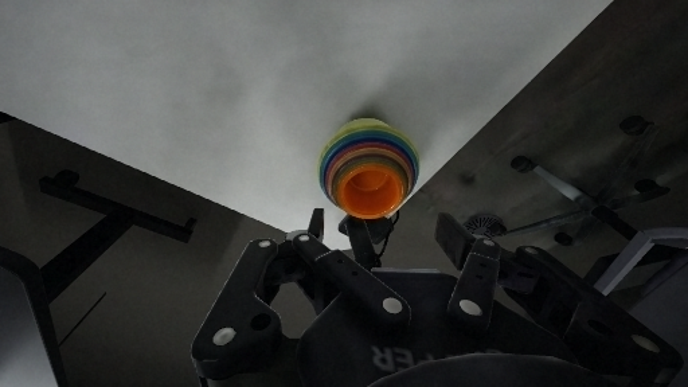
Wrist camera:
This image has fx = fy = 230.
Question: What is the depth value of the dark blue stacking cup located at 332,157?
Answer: Around 17.4 cm.

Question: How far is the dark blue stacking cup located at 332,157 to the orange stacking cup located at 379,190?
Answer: Around 5.4 cm.

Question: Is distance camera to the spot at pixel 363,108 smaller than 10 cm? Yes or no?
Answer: No.

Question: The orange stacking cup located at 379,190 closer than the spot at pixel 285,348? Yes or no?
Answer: No.

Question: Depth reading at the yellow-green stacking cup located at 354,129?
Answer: Around 17.0 cm.

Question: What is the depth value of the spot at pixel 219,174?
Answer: Around 24.8 cm.

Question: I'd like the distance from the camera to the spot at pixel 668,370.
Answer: Around 6.4 cm.

